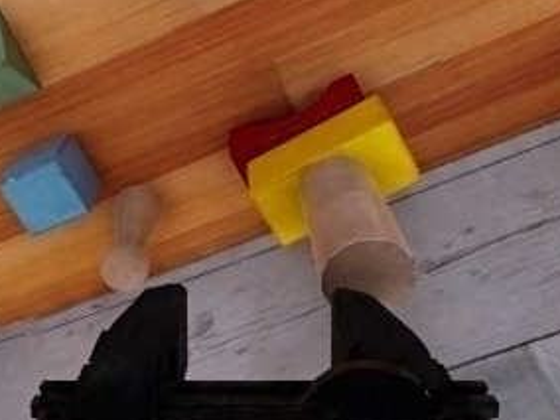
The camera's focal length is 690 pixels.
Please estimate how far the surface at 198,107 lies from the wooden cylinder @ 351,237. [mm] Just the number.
127
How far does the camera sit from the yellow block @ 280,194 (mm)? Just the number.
262
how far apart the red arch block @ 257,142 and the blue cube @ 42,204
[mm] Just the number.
96
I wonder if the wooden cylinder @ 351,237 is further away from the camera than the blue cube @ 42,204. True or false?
false
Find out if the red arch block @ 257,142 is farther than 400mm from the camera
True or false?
false
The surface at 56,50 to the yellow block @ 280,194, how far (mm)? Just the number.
118
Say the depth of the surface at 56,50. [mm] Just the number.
287
